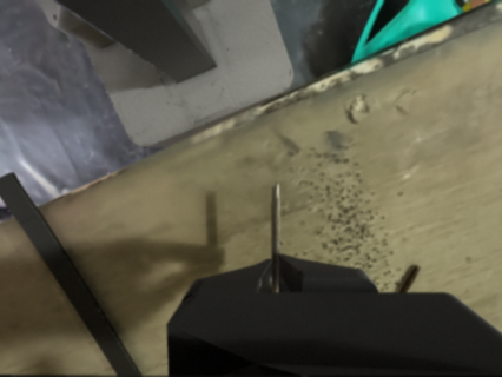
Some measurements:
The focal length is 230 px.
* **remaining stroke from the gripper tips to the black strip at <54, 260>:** 1.3 in
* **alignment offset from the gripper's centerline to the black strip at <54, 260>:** left 6.4 in, down 0.5 in
